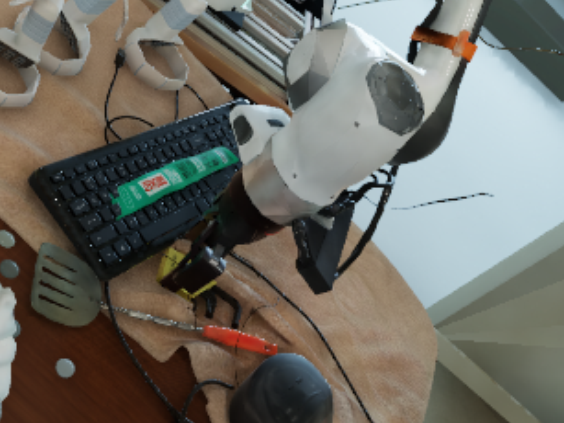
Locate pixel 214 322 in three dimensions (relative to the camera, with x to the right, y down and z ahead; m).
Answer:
(-0.076, 0.124, 0.934)

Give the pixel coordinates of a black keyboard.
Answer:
(79, 190)

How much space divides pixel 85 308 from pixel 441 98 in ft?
1.37

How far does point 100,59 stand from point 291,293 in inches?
15.40

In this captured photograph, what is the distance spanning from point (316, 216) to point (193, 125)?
31.3cm

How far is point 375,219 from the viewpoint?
0.96 meters

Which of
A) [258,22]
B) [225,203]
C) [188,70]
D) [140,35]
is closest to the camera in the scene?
[225,203]

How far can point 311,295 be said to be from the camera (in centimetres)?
111.3

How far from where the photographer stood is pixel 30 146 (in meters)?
0.89

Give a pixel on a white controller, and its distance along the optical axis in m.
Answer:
(37, 26), 0.894 m

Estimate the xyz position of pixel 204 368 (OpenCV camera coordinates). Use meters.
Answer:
(-0.082, 0.167, 0.891)

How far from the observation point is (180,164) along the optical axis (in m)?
1.02

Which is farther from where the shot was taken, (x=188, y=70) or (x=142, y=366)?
(x=188, y=70)

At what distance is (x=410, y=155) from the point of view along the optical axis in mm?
842

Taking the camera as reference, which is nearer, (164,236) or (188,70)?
(164,236)

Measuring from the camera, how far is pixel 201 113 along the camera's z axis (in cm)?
113.1

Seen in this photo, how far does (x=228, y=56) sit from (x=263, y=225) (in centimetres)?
61.8

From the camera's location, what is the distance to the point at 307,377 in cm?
94.0

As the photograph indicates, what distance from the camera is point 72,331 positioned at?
82.8 centimetres
